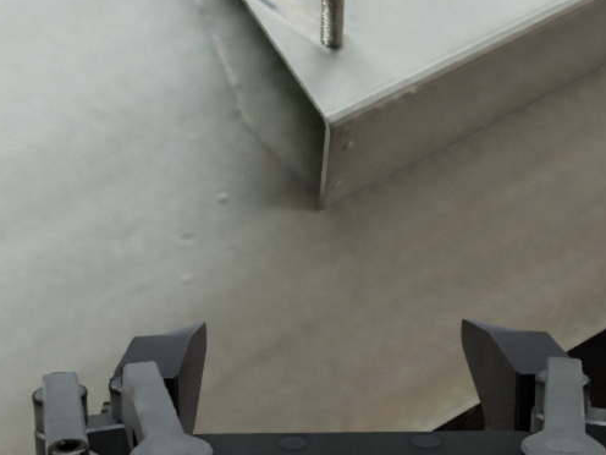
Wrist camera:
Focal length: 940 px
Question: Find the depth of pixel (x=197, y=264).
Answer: 272 mm

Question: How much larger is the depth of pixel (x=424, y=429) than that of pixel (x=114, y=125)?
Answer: 100 mm

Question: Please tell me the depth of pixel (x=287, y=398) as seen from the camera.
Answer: 299 mm

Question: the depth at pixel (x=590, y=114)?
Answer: 310 mm

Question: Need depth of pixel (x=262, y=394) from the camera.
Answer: 293 mm

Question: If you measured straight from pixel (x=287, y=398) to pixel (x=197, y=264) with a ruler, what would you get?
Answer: 57 mm

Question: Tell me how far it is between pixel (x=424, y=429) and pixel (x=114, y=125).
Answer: 178 mm

